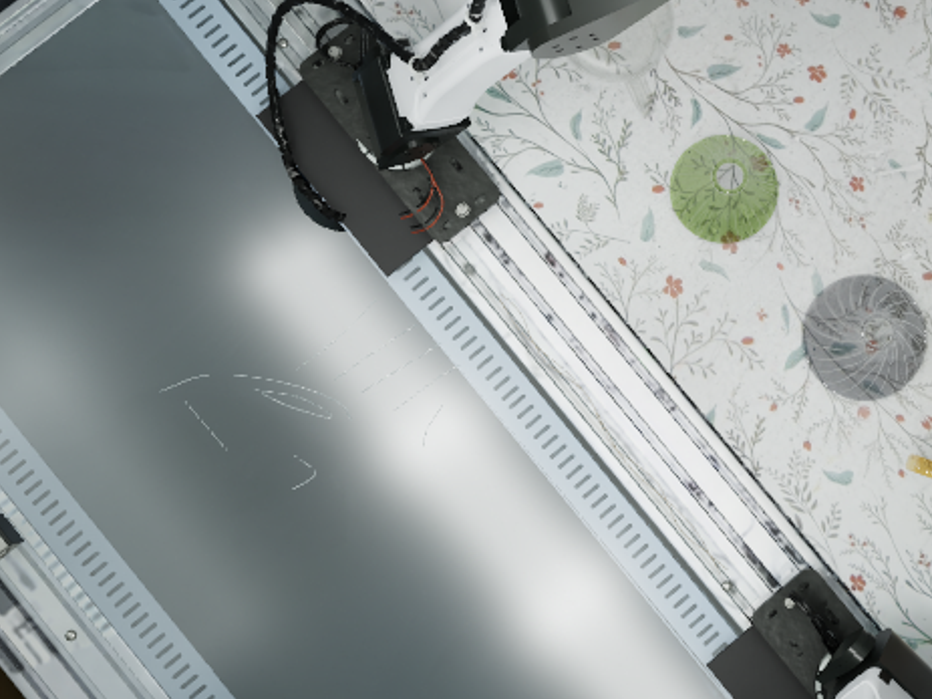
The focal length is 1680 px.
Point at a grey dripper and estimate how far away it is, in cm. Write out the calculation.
Position in the image: (842, 351)
Edges: (819, 293), (908, 382)
Apparent size = sqrt((908 - 819)**2 + (382 - 293)**2) = 126 px
Actual size ~ 10.9 cm
Distance from the camera = focal length * actual size / apparent size = 1680 * 10.9 / 126 = 145.3 cm
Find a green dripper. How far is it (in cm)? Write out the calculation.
Position in the image: (721, 208)
Edges: (724, 134), (724, 243)
Apparent size = 243 - 134 = 109 px
Actual size ~ 9.4 cm
Distance from the camera = focal length * actual size / apparent size = 1680 * 9.4 / 109 = 144.9 cm
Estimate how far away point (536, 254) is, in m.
1.46
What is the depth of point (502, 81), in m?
1.47
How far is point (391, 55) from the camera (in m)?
1.30
